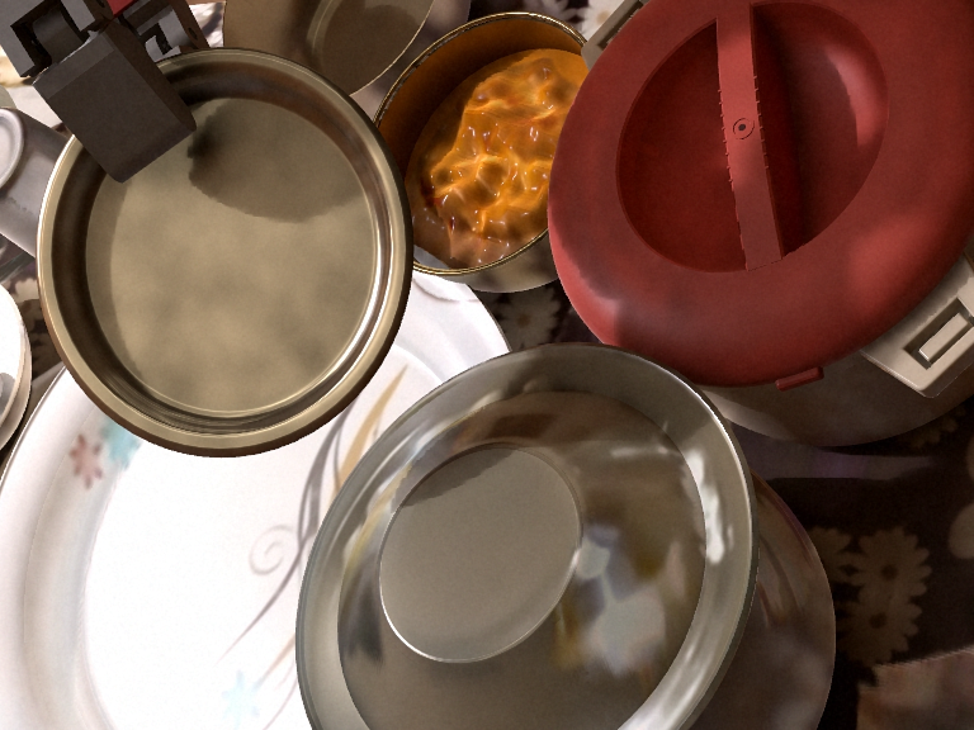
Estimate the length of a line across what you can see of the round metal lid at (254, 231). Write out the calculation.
Real size ≈ 15.0 cm
Edge pixels: (77, 384), (376, 126)
Size in the image = √((376 − 77)² + (384 − 126)²) = 395 px
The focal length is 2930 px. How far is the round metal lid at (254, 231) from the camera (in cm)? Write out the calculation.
Distance from the camera = focal length × real size / size in the image = 2930 × 15.0 / 395 = 111.3 cm
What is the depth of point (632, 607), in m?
1.017
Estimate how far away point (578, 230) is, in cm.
112.9
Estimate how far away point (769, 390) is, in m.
1.085
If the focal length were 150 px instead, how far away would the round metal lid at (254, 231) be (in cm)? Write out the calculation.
Distance from the camera = focal length × real size / size in the image = 150 × 15.0 / 395 = 5.7 cm
